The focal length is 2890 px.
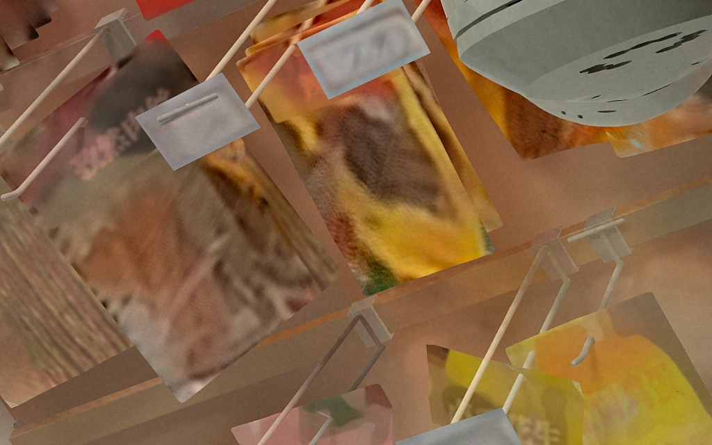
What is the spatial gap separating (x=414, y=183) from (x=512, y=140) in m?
0.108

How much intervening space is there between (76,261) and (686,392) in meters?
0.462

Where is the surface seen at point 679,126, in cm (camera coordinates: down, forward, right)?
(-6.8, 203.0, 22.8)

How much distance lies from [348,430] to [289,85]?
1.004 ft

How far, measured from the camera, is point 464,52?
0.971 metres

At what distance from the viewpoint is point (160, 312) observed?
85.18 inches

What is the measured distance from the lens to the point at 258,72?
2043 millimetres

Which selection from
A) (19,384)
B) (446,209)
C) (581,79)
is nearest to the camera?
(581,79)

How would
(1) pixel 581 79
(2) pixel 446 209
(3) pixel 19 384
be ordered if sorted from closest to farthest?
(1) pixel 581 79
(2) pixel 446 209
(3) pixel 19 384

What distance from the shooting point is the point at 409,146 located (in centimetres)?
204.2

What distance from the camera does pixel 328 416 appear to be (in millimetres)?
2207

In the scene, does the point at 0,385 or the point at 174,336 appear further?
the point at 0,385

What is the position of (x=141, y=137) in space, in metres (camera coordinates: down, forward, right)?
(-0.063, 2.148, -0.160)

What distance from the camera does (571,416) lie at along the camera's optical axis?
209.7cm

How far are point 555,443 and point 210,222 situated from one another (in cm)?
30.5

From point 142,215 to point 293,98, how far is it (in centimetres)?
17.3

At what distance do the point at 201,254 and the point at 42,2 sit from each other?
0.238 meters

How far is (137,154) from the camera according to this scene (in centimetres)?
214.8

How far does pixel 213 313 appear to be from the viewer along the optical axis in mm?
2170

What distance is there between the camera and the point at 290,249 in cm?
218.1

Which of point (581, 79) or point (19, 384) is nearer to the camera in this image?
point (581, 79)

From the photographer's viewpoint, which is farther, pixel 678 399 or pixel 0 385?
pixel 0 385

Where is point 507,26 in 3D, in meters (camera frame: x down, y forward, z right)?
(-0.064, 0.943, 0.050)
